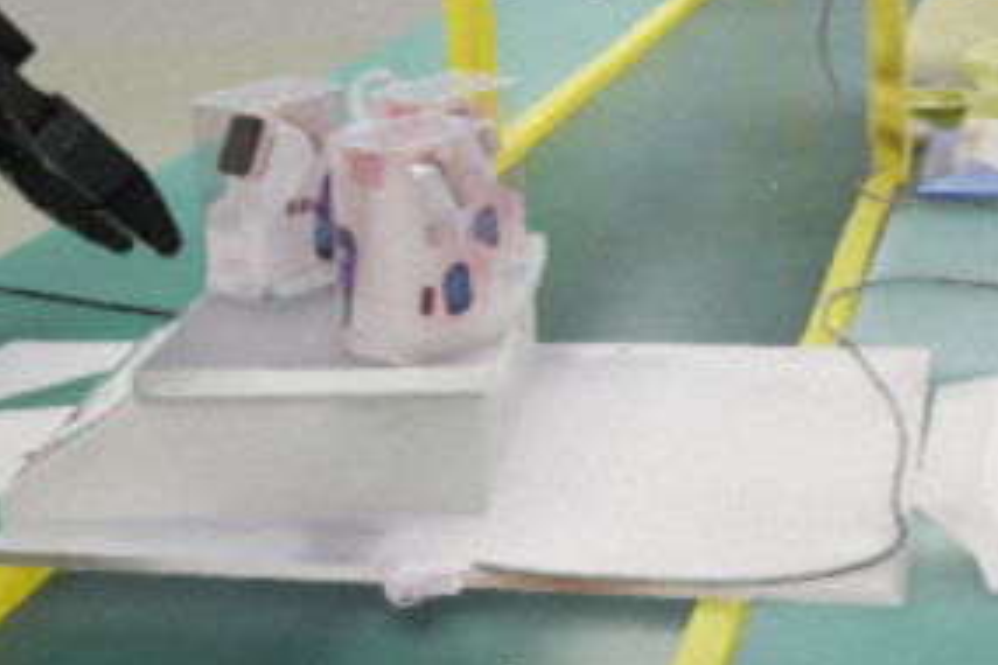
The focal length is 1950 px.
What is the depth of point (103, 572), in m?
1.191
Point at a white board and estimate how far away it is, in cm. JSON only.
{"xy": [569, 498], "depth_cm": 118.8}
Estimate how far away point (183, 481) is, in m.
1.179
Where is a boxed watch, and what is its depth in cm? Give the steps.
Pixel: (442, 239)
Opposite edges: (407, 116), (426, 363)
Span in pixels = √((426 - 407)² + (363 - 116)²) = 248 px
True span ≈ 15.1 cm
Depth = focal length · true span / span in pixels = 1950 · 15.1 / 248 = 118.7 cm
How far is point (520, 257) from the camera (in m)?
1.328
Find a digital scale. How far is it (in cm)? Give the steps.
Pixel: (309, 442)
Opposite edges: (70, 413), (521, 404)
Span in pixels = √((521 - 70)² + (413 - 404)²) = 451 px
True span ≈ 29.3 cm
Depth = focal length · true span / span in pixels = 1950 · 29.3 / 451 = 126.7 cm
